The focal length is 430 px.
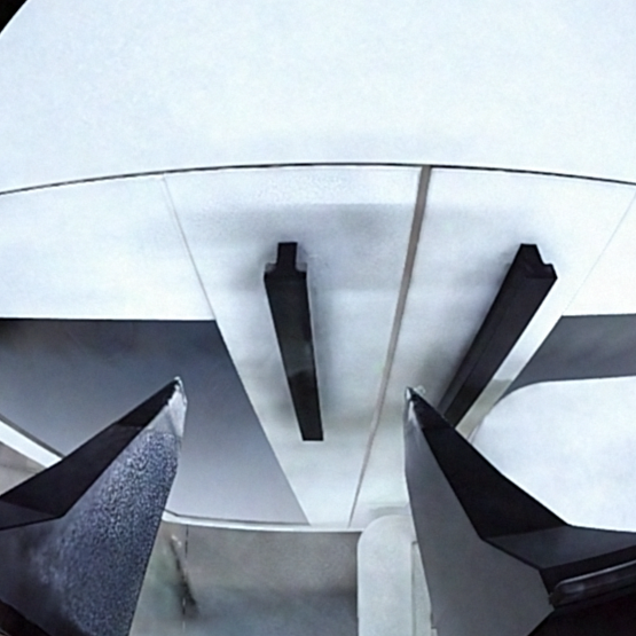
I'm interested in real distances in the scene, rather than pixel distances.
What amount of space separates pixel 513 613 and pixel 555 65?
10.5 cm

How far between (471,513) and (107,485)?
0.221ft

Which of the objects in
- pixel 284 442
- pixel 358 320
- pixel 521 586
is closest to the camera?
pixel 521 586

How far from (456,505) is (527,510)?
0.49 inches

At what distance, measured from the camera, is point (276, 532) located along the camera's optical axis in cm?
85.7

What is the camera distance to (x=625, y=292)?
14.6cm

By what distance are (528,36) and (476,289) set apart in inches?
3.61

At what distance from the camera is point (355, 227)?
0.123 metres

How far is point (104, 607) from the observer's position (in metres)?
0.068

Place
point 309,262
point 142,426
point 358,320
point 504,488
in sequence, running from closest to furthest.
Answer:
point 504,488, point 142,426, point 309,262, point 358,320

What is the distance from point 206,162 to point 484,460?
0.094m

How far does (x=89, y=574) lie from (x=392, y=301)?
125 millimetres

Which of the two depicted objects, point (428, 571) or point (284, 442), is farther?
point (284, 442)

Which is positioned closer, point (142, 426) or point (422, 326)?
point (142, 426)

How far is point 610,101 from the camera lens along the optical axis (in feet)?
0.262

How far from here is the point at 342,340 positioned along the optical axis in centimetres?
17.6

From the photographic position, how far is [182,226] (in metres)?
0.123

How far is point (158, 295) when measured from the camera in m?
0.152

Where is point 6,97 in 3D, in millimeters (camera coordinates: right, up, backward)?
(-81, 55, -81)

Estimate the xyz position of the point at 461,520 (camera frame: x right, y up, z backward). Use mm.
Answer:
(24, -35, -66)

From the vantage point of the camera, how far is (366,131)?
95 millimetres

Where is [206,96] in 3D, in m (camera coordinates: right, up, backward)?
(-0.026, 0.050, -0.087)

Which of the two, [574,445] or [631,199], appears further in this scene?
[574,445]
